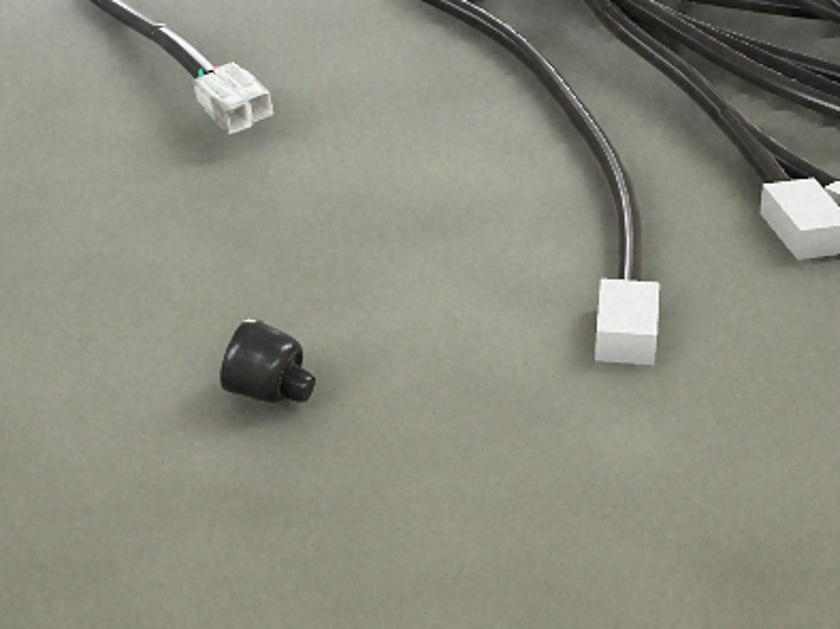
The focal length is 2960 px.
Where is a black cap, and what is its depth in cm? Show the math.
Location: (269, 369)
Endpoints: (226, 350), (315, 377)
Apparent size = sqrt((315 - 226)^2 + (377 - 350)^2) = 93 px
True size ≈ 2.3 cm
Depth = focal length * true size / apparent size = 2960 * 2.3 / 93 = 73.2 cm
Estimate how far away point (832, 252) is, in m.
0.791
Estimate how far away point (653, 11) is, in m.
0.877
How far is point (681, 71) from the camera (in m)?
0.860
